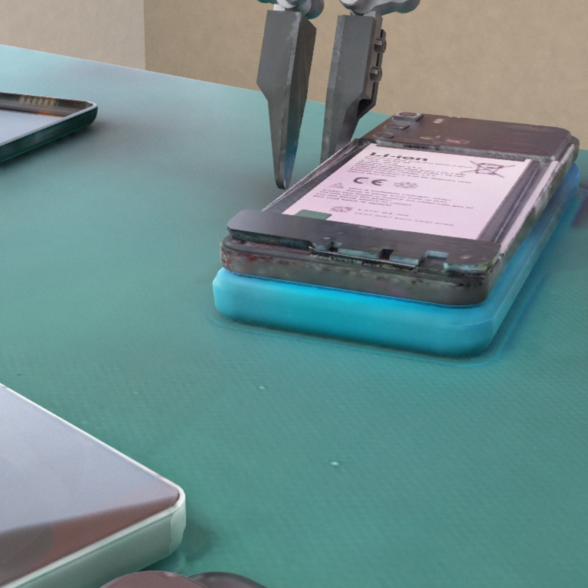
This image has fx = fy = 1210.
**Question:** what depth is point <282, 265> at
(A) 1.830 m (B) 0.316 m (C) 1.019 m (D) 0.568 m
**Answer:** (B)

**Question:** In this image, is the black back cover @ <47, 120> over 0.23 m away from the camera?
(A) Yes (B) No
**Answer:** (A)

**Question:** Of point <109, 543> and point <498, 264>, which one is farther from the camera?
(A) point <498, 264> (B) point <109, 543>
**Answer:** (A)

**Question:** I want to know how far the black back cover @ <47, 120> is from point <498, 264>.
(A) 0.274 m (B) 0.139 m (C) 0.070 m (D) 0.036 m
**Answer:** (A)

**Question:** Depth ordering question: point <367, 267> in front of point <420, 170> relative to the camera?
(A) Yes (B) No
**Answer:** (A)

